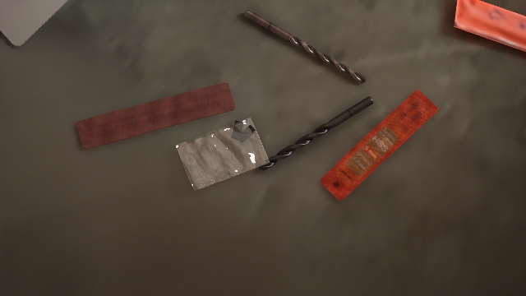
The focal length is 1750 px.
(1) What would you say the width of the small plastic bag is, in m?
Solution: 0.04 m
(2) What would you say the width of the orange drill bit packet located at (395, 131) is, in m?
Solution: 0.02 m
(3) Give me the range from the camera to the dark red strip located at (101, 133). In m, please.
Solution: 1.30 m
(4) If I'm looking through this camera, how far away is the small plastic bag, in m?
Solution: 1.29 m
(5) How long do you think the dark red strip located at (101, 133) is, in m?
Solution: 0.12 m
